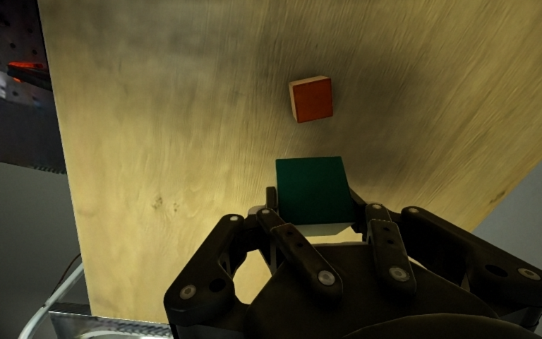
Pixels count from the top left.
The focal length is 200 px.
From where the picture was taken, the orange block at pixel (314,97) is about 8 inches away.
